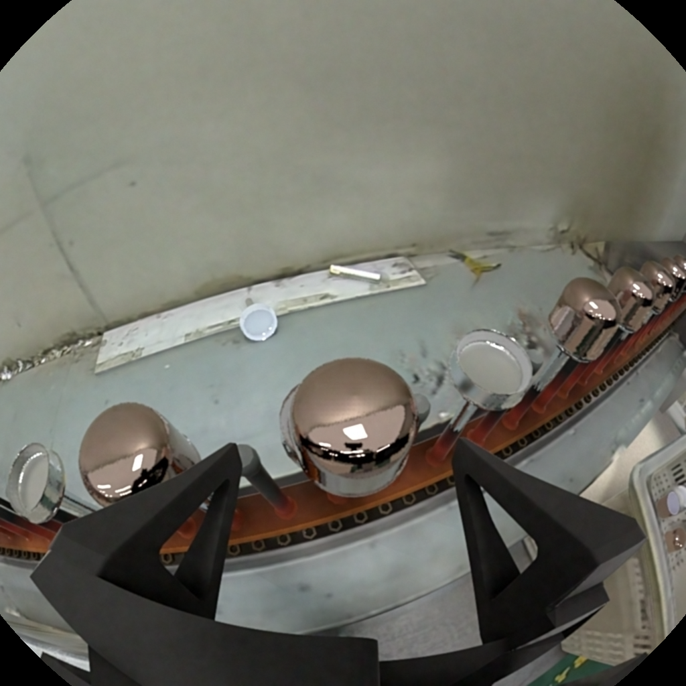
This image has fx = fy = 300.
I need to move sideways to line up with the white round holder @ x=254, y=323, and the move is 5.2in left.
I need to move sideways to line up with the white strip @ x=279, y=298, and the move is 4.3in left.
I need to move sideways to line up with the point at x=594, y=323, and the move is 6.6in right.
I need to move sideways to line up with the point at x=298, y=518, and the move is 1.7in left.
Only counting the approach direction, the white strip is forward of the fingertip plane by 15.4in.
The fingertips would draw even with the white round holder @ x=254, y=323 after a forward move of 12.2in.
Relative to the gripper's fingertips, the point at x=344, y=404 is positioned 0.0in left, 0.8in up and 0.2in forward.
